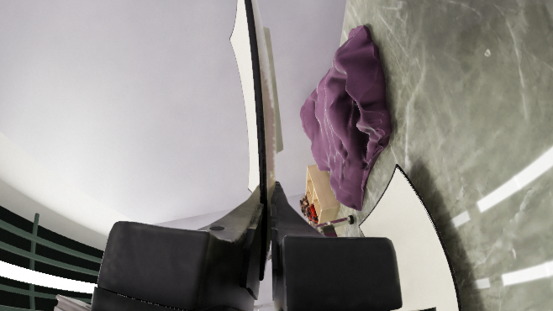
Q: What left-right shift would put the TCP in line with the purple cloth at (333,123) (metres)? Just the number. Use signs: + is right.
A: 0.081
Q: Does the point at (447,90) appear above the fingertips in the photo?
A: yes
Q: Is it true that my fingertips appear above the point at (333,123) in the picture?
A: no
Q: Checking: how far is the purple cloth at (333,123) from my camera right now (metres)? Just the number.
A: 0.371
